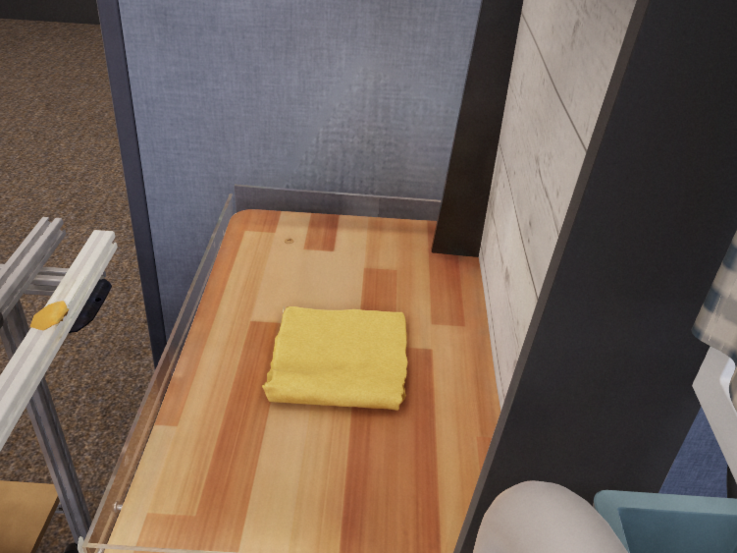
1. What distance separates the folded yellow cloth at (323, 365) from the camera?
51.6 cm from the camera.
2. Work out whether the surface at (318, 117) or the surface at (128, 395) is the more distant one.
That's the surface at (128, 395).
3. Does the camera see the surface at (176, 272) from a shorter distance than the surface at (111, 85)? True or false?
false
